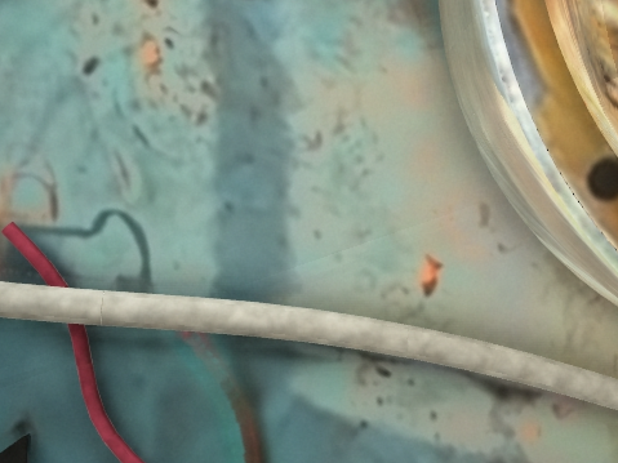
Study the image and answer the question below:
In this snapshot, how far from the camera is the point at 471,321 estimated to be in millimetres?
180

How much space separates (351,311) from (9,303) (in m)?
0.050

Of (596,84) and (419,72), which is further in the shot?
(419,72)

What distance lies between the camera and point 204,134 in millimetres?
180

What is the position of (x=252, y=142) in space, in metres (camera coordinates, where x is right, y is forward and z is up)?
(-0.009, 0.180, 0.013)

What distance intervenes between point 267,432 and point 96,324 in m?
0.031

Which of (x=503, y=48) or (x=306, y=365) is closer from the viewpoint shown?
(x=503, y=48)

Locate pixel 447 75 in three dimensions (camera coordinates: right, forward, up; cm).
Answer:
(2.1, 17.9, 2.4)

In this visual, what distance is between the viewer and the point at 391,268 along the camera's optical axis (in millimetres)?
180

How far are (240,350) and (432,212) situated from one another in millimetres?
36

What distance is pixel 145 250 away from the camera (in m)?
0.181

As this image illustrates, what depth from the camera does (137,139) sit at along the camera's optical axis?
0.592 ft

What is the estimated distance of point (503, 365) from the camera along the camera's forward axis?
175 millimetres

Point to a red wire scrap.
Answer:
(93, 409)

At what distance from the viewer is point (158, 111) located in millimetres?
180

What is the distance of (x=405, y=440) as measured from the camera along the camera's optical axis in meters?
0.180

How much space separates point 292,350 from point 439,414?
24 millimetres
